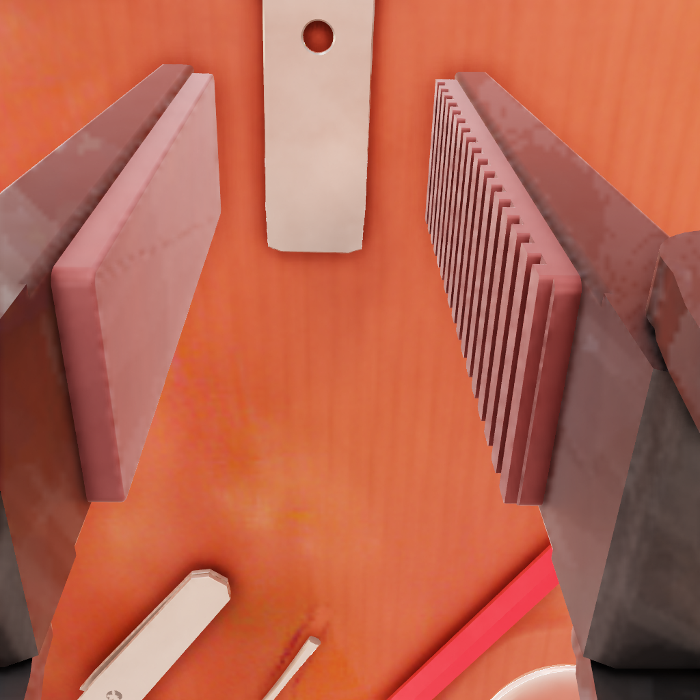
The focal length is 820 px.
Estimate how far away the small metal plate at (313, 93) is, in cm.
14.2
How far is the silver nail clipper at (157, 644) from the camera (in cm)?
20.5
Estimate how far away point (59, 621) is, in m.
0.20
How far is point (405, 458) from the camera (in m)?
0.18
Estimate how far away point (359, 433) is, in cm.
17.7
